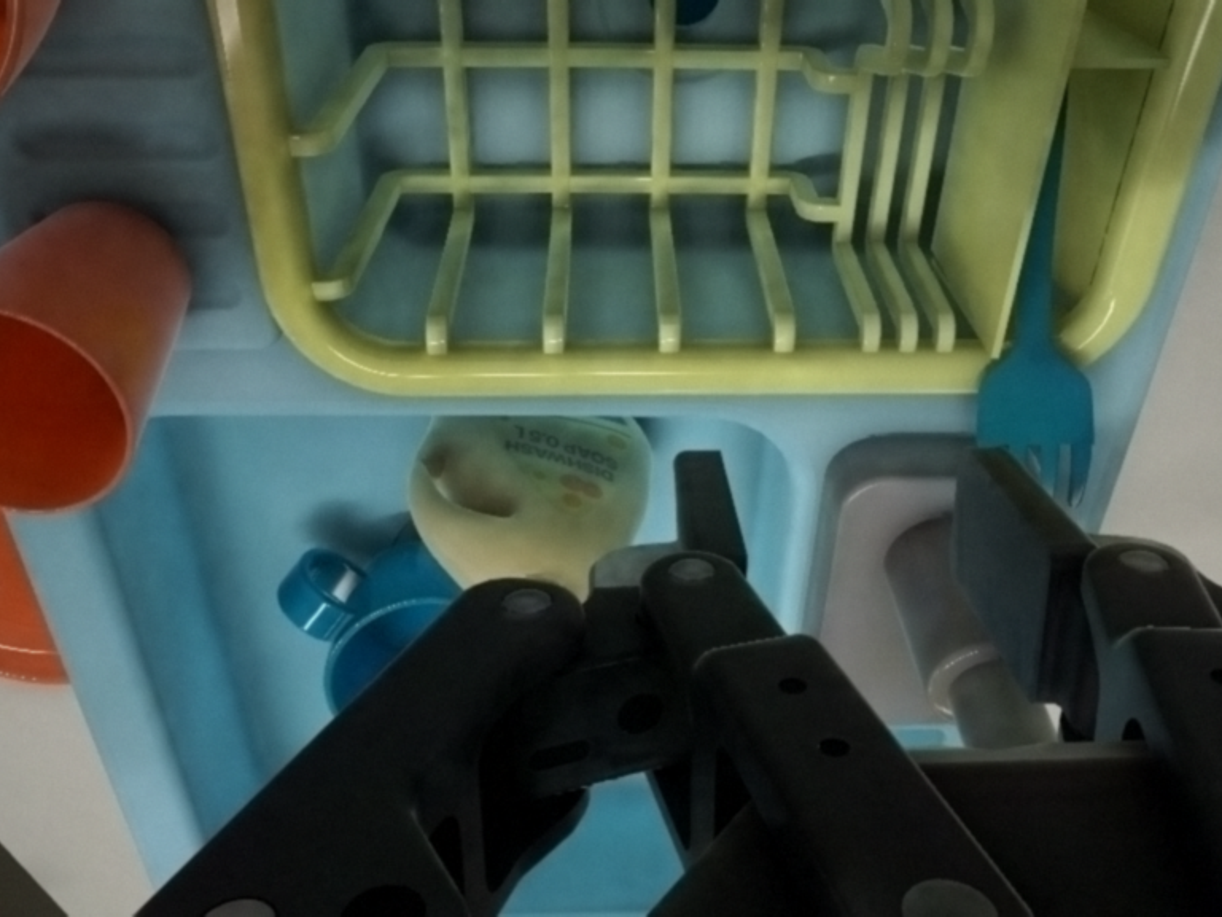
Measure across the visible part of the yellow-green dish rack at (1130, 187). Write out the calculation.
Real size ≈ 18.2 cm
Edges: (245, 198), (1181, 198)
Apparent size = 1181 − 245 = 936 px
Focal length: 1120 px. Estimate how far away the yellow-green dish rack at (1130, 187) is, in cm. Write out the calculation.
Depth = focal length × real size / apparent size = 1120 × 18.2 / 936 = 21.8 cm
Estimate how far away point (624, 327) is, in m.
0.26
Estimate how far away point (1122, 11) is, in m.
0.22
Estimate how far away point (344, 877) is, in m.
0.08
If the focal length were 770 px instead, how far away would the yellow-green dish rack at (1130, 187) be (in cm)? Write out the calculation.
Depth = focal length × real size / apparent size = 770 × 18.2 / 936 = 15.0 cm
